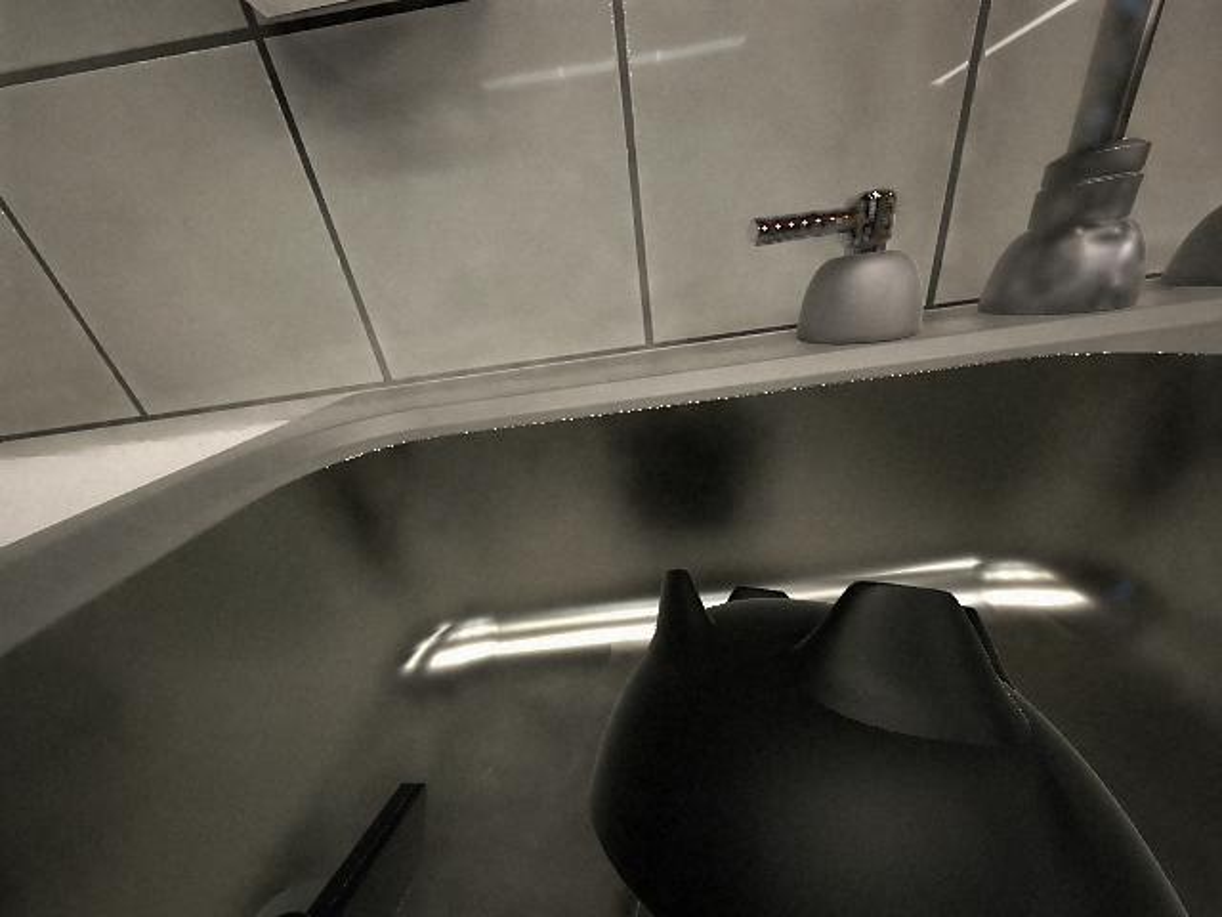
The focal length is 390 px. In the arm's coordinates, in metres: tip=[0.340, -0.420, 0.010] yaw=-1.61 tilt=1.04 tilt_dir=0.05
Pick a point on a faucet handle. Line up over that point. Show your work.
Faucet handle: pixel (865, 220)
Where the gripper would land: (596, 839)
Error right in the image ≈ 0.151 m
Error up in the image ≈ 0.142 m
Image right, in the arm's axes = (cos(yaw), sin(yaw)) = (cos(-1.61), sin(-1.61)) = (-0.039, -0.999)
Image up, in the arm's axes = (-sin(yaw), cos(yaw)) = (0.999, -0.039)
Move = error right * image right + error up * image up = 0.151 * (-0.039, -0.999) + 0.142 * (0.999, -0.039) = (0.136, -0.156) m
New position = tip + move = (0.340, -0.420) + (0.136, -0.156) = (0.476, -0.576) m
Distance to move = sqrt(0.136^2 + (-0.156)^2) = 0.207 m
Lined up before moving (within 0.02 m)? 0.207 >= 0.02, so no
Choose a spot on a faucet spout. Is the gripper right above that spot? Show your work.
Faucet spout: pixel (1116, 102)
Where the gripper would land: (596, 839)
Error right in the image ≈ 0.253 m
Error up in the image ≈ 0.146 m
Image right, in the arm's axes = (cos(yaw), sin(yaw)) = (cos(-1.61), sin(-1.61)) = (-0.039, -0.999)
Image up, in the arm's axes = (-sin(yaw), cos(yaw)) = (0.999, -0.039)
Move = error right * image right + error up * image up = 0.253 * (-0.039, -0.999) + 0.146 * (0.999, -0.039) = (0.136, -0.258) m
New position = tip + move = (0.340, -0.420) + (0.136, -0.258) = (0.476, -0.678) m
Distance to move = sqrt(0.136^2 + (-0.258)^2) = 0.292 m
Lined up (within 0.02 m)? 0.292 >= 0.02, so no
